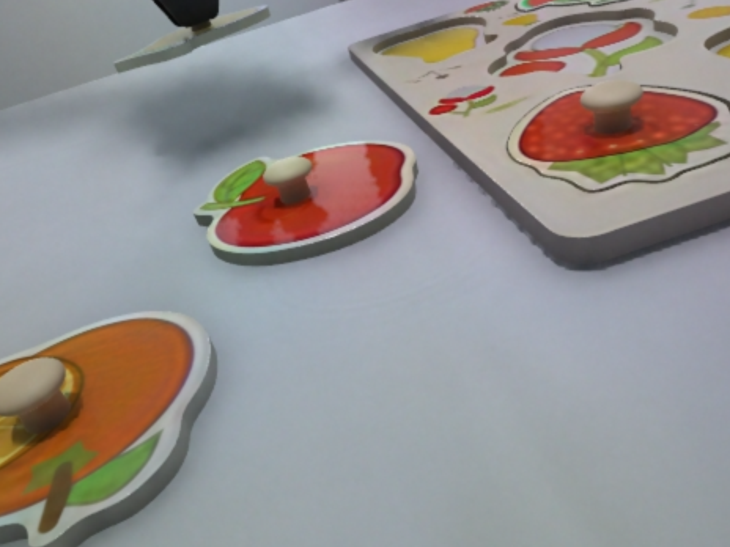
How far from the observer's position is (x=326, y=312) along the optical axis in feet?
0.41

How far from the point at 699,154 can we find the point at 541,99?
5.8cm

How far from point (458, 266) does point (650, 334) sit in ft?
0.13

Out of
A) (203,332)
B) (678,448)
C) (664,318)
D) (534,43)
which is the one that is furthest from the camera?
(534,43)

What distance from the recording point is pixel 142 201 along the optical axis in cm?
20.7

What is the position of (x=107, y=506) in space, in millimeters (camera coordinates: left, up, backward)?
(37, -33, -90)

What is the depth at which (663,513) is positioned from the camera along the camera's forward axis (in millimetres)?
73

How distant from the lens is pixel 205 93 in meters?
0.32

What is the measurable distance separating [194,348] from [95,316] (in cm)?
4.3

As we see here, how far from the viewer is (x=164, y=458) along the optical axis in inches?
3.74

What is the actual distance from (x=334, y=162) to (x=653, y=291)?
0.10 metres

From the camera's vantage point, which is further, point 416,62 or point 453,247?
point 416,62

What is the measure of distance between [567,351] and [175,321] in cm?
7.6

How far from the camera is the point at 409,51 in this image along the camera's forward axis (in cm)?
27.6

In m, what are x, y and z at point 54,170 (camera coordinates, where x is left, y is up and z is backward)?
(0.135, 0.045, -0.271)

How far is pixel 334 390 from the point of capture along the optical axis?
104 millimetres

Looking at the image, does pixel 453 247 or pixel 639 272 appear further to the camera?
pixel 453 247

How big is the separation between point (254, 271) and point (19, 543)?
0.236 feet

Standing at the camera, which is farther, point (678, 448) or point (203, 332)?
point (203, 332)

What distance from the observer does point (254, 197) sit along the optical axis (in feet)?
0.57

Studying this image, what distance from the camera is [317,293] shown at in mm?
131

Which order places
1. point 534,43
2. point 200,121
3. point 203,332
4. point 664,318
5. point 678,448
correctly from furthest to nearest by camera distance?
point 200,121 → point 534,43 → point 203,332 → point 664,318 → point 678,448

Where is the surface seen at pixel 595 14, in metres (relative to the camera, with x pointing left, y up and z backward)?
(-0.087, 0.098, -0.240)
